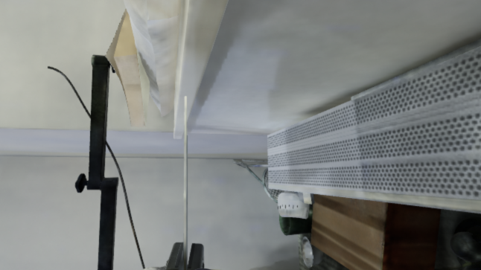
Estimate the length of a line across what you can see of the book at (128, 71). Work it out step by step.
Real span: about 15.6 cm
Opposite edges: (116, 32), (145, 127)
Span in the image = sqrt((145 - 116)^2 + (127 - 32)^2) = 99 px
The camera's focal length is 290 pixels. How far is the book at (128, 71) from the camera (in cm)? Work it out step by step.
Depth = focal length * real span / span in the image = 290 * 15.6 / 99 = 45.7 cm
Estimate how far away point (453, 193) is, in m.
0.22
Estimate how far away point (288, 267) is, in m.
1.66
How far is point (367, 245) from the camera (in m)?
0.87
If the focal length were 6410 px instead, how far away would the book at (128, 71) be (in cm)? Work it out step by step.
Depth = focal length * real span / span in the image = 6410 * 15.6 / 99 = 1010.1 cm
